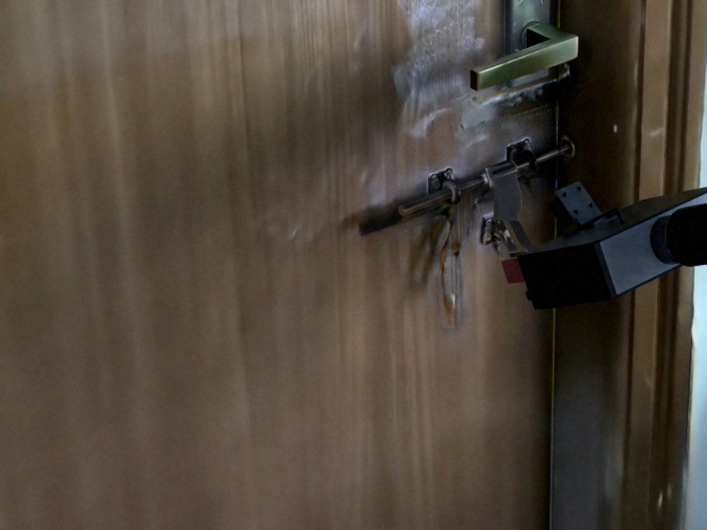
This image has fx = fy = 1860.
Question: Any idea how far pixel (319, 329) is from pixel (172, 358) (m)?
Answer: Pixel (319, 329) and pixel (172, 358) are 0.14 m apart.

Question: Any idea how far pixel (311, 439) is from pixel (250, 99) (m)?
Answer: Pixel (311, 439) and pixel (250, 99) are 0.31 m apart.

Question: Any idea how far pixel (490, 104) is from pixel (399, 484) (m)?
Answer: Pixel (490, 104) and pixel (399, 484) are 0.34 m apart.

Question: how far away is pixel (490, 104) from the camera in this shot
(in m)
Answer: The camera sees pixel (490, 104) at a depth of 1.50 m.

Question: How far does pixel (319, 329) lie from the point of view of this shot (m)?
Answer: The estimated depth of pixel (319, 329) from the camera is 1.47 m.

